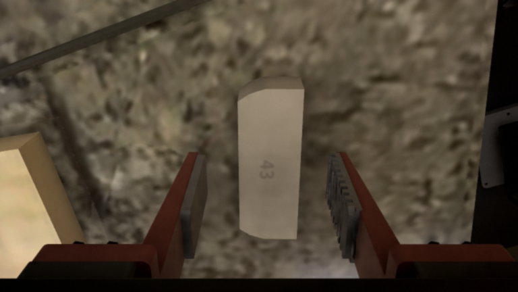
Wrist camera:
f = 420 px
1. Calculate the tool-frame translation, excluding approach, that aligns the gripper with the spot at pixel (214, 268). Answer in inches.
Left: 1.0 in, down: 2.5 in
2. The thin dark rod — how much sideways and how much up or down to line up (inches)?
Left: 3.2 in, up: 1.8 in
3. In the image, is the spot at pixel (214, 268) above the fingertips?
No
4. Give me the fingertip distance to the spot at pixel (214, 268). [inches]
2.8 in
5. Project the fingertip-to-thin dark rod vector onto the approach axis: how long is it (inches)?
0.6 in
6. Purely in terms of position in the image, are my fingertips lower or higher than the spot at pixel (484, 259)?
Higher
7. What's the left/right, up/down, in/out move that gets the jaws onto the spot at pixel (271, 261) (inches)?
Right: 0.1 in, down: 2.4 in, forward: 0.8 in
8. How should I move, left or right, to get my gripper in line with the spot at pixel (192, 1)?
Left
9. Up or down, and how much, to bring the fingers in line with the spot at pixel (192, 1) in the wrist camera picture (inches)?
Up: 2.5 in
